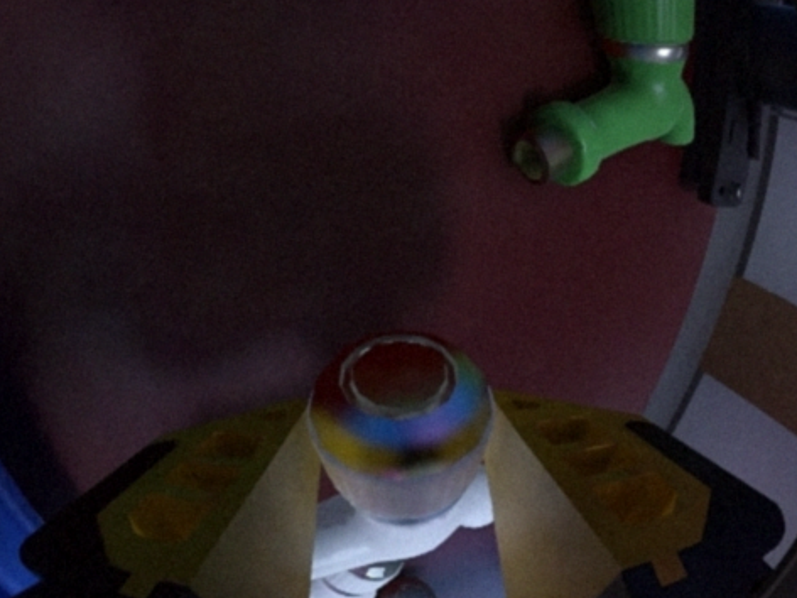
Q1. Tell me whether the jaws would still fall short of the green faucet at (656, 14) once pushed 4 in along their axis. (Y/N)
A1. N.

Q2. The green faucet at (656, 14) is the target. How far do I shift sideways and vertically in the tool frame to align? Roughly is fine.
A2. It's 9 cm to the right and 11 cm up in the gripper's frame.

